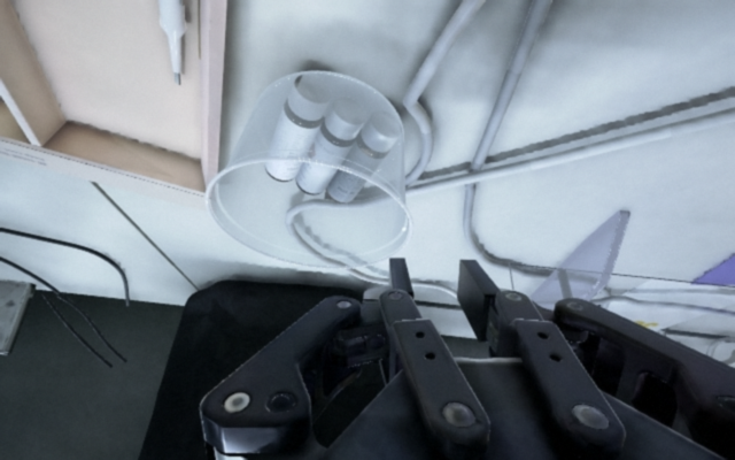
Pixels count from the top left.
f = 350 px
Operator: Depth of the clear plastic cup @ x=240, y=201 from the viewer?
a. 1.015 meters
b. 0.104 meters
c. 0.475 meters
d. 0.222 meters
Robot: d
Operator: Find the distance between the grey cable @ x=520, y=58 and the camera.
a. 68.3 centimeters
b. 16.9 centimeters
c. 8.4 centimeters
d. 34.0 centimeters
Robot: b
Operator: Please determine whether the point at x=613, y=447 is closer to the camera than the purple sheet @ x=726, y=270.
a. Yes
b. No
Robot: a
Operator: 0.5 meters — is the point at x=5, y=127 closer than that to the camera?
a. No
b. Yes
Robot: b
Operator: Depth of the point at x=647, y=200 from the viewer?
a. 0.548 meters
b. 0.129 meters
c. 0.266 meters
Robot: c
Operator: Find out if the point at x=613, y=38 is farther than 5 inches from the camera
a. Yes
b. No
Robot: a
